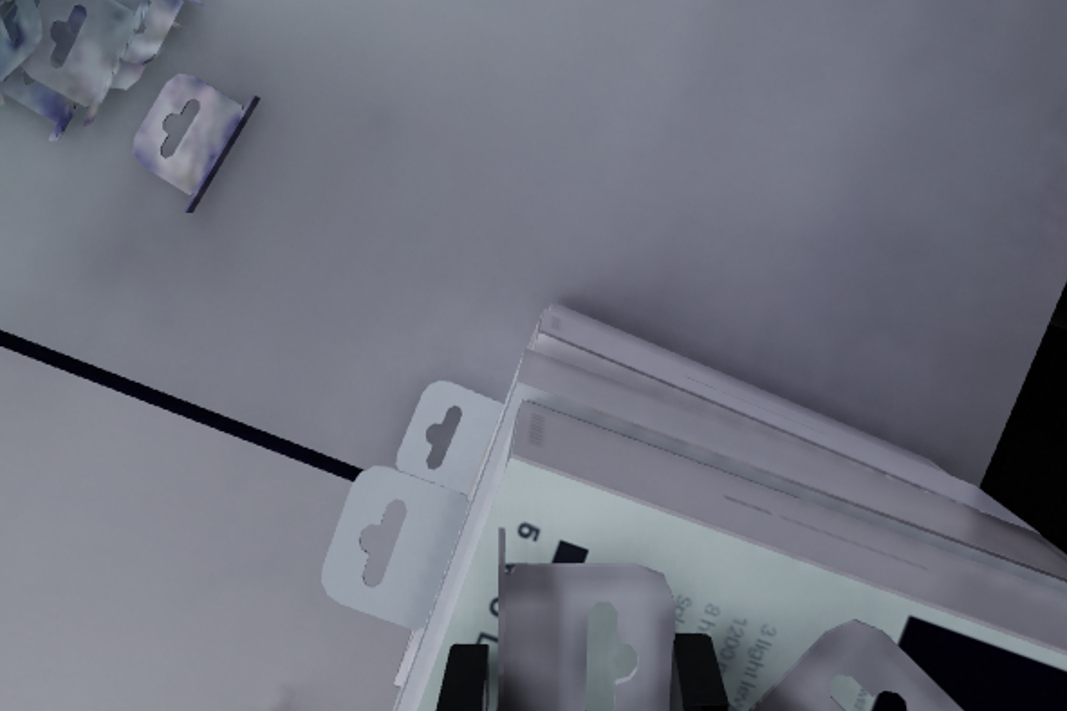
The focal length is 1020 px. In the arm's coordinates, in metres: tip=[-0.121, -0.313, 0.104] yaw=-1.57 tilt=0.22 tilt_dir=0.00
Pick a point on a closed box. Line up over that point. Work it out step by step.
Closed box: at (959, 533)
Spot straight below the gripper: (578, 653)
Offset right in the image ≈ 0.098 m
Offset up in the image ≈ 0.006 m
Image right, in the arm's axes = (cos(yaw), sin(yaw)) = (cos(-1.57), sin(-1.57)) = (0.001, -1.000)
Image up, in the arm's axes = (-sin(yaw), cos(yaw)) = (1.000, 0.001)
Move = offset right · image right + offset up · image up = 0.098 · (0.001, -1.000) + 0.006 · (1.000, 0.001) = (0.006, -0.098) m
Target = tip + move = (-0.121, -0.313) + (0.006, -0.098) = (-0.115, -0.411) m
Distance to move = √(0.006² + (-0.098)²) = 0.098 m
Lined up before moving (within 0.02 m)? 0.098 ≥ 0.02, so no
